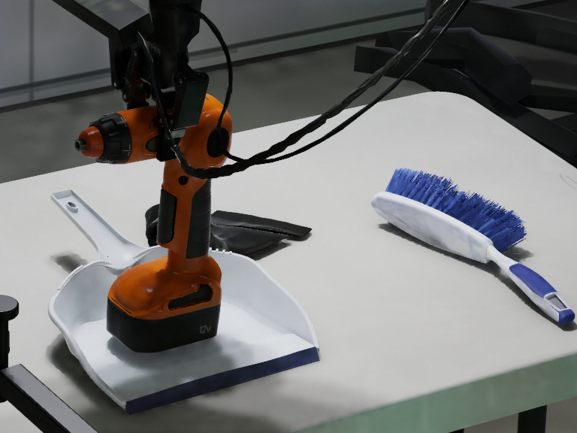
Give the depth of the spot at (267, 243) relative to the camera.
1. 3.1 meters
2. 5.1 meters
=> 1.
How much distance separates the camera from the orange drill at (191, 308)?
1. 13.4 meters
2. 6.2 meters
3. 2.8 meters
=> 3.
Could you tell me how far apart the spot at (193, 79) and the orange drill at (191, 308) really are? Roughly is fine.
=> 0.3 meters
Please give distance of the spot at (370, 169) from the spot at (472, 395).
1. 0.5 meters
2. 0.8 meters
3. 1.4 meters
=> 1.
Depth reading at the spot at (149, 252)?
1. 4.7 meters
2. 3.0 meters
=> 2.
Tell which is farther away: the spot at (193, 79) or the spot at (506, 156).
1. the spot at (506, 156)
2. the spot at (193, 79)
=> 1.
